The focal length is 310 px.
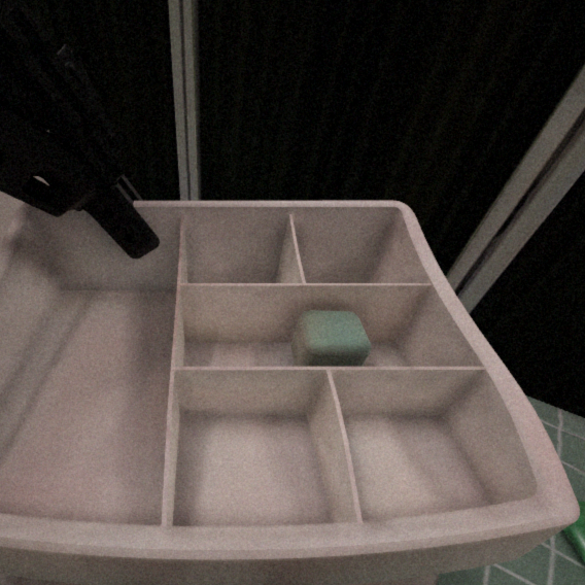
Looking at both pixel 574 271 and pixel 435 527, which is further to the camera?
pixel 574 271

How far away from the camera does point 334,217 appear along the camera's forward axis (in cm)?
18.8

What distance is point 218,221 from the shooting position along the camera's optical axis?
0.171 meters

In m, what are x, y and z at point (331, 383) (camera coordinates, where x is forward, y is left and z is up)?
(0.116, -0.010, -0.034)

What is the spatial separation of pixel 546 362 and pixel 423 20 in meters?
0.609

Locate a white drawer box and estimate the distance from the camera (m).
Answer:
(210, 474), 0.105 m

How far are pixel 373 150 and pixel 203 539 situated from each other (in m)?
0.597

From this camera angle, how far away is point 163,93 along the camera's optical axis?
51.4cm

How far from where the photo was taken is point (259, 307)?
0.499 ft

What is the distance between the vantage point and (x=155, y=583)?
0.247 feet

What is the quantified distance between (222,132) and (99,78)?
301mm

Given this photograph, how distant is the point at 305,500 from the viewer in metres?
0.108

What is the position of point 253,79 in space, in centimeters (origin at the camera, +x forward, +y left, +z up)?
(51.2, 7.8, 30.8)

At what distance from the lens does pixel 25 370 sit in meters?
0.117

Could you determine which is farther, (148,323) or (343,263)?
(343,263)

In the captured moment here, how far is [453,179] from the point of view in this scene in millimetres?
620

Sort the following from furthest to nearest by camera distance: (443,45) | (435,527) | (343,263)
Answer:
(443,45)
(343,263)
(435,527)

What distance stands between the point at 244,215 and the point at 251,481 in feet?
0.427
